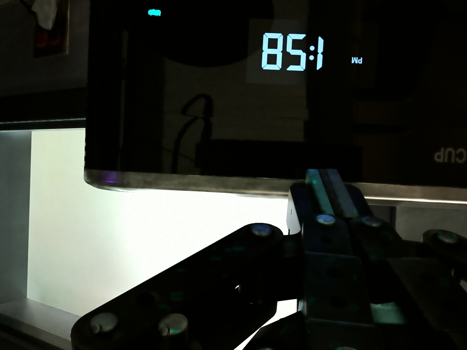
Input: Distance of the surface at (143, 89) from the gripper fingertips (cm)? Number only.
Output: 8.3
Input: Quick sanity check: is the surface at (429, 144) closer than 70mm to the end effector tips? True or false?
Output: true
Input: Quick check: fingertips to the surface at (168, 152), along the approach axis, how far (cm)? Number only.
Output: 2.3
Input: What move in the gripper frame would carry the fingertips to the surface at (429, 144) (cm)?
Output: right by 4.7; up by 1.2; forward by 2.2
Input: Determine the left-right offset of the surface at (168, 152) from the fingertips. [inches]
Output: left by 2.3
